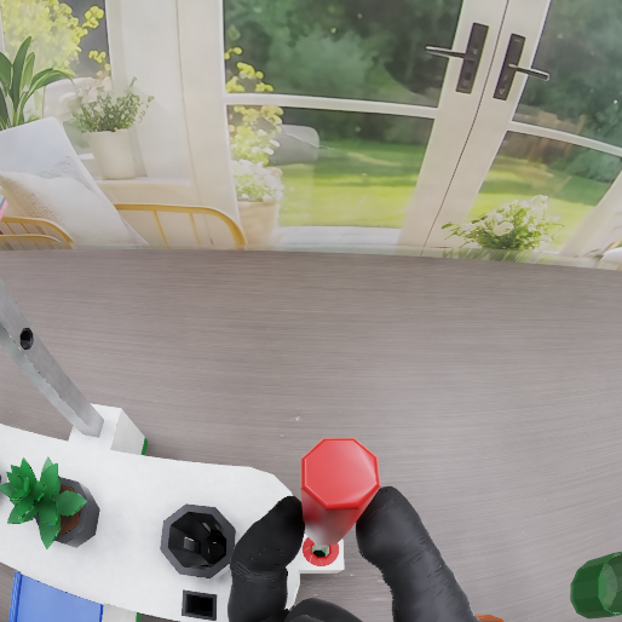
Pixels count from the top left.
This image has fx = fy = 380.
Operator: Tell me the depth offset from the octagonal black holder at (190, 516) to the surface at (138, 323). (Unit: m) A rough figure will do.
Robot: My estimate is 0.20 m.
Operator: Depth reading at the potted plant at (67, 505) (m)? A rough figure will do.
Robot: Maybe 0.18 m.
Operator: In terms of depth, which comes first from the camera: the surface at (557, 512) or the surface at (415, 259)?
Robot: The surface at (557, 512) is the nearer one.
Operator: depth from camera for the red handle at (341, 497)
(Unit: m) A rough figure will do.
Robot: Its depth is about 0.07 m.
